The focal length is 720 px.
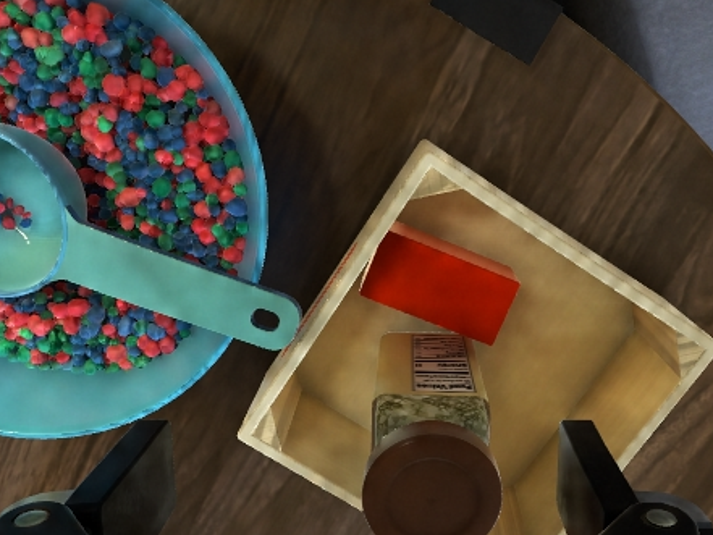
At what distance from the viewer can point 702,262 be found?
31.2 cm

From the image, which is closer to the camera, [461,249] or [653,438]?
[461,249]

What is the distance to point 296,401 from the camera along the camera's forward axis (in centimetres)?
32.1

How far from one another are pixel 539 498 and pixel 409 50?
199mm

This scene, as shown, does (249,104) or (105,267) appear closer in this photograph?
(105,267)

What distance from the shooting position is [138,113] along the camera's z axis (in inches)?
10.41

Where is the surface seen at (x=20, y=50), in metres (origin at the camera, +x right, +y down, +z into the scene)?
(-0.119, -0.077, 0.267)

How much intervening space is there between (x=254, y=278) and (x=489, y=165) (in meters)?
0.116

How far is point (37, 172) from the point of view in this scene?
28.2 centimetres

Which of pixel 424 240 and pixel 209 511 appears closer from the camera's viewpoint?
pixel 424 240

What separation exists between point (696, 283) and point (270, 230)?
19.1cm

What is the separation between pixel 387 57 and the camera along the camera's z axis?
0.987 feet

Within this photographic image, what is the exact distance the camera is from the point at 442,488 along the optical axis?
0.749 ft

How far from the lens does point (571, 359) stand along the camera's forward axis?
32.4 cm

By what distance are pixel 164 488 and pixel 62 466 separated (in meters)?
0.227

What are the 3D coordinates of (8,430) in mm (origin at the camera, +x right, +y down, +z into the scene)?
(-128, 60, 279)

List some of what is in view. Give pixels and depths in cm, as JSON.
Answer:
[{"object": "blue bowl", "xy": [102, 403], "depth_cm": 28.5}]

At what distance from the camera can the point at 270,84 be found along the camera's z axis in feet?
1.007
